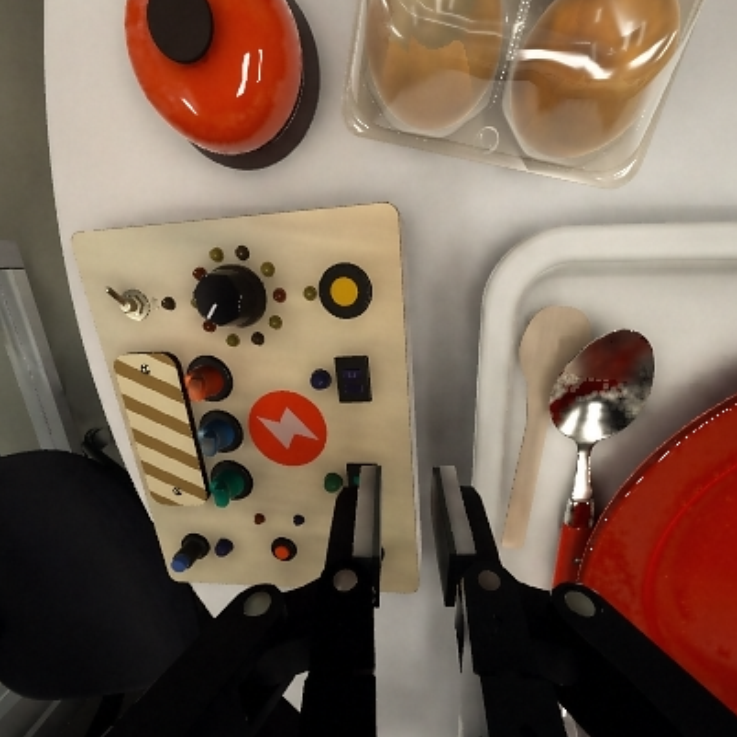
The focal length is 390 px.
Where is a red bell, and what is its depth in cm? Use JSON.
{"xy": [202, 10], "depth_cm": 12.8}
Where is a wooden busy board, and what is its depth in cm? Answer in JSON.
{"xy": [263, 407], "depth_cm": 18.9}
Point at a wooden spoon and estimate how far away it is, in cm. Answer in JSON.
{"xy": [541, 371], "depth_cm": 18.7}
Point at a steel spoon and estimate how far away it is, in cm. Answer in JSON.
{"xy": [626, 358], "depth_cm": 16.6}
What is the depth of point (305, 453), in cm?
19.4
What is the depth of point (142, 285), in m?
0.18
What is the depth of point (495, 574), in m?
0.09
